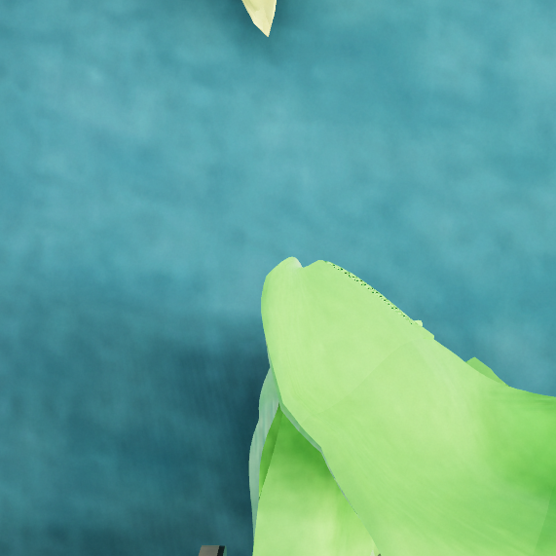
How far away from the viewer does point <245, 253> sit (centimetres)? Return JSON. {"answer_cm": 19.1}
Can you tell how far point <408, 285> is from the camera (centimetres)? Return JSON. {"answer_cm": 19.2}
What is the distance between point <408, 285> and point <51, 212>, measured point to point (centimetres)? Return JSON. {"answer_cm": 14.1}
Does point <290, 414> fall at a range of less than 3.3 cm from the camera? Return JSON. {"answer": false}
Check: point <319, 243> nearer than 40 cm to camera? Return JSON. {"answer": true}
Let me know the depth of point <5, 431>. Use centimetres. Return JSON. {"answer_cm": 19.2}
quick q: point <51, 212> under 30 cm from the cam? Return JSON. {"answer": true}
